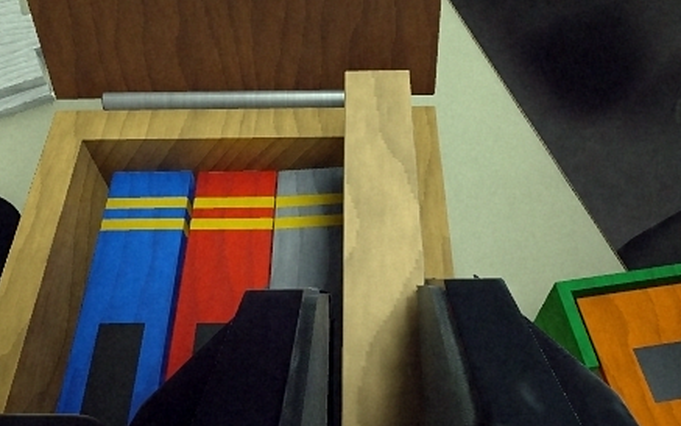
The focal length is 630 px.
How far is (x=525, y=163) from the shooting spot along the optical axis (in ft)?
0.760

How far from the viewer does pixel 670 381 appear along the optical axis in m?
0.138

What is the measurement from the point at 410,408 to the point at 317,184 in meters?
0.063

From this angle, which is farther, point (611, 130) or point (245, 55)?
point (611, 130)

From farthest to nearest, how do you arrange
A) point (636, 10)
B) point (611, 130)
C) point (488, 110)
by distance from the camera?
point (636, 10) → point (611, 130) → point (488, 110)

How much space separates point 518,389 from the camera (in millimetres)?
44

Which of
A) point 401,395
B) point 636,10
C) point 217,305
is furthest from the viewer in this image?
point 636,10

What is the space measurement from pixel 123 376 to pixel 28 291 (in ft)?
0.068

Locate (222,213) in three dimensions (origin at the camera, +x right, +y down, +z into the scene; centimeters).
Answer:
(-2.3, 0.0, 12.3)

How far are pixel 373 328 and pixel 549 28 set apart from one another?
1506 millimetres

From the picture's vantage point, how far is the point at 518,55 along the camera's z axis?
1394mm

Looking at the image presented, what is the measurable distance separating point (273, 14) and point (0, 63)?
0.182 metres

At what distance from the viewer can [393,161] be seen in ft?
0.305

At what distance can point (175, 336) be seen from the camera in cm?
10.8

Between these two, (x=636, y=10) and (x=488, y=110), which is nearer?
(x=488, y=110)

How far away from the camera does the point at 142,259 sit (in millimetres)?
117

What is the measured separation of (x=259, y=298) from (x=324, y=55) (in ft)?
0.233

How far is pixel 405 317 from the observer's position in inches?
3.05

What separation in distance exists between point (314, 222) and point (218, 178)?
0.073ft

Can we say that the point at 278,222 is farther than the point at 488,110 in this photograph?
No

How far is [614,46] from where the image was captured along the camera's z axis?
1.405m

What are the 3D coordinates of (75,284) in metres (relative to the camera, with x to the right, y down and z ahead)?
(-0.049, 0.013, 0.118)

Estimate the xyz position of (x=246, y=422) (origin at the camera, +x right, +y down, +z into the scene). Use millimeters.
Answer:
(-6, 14, 43)
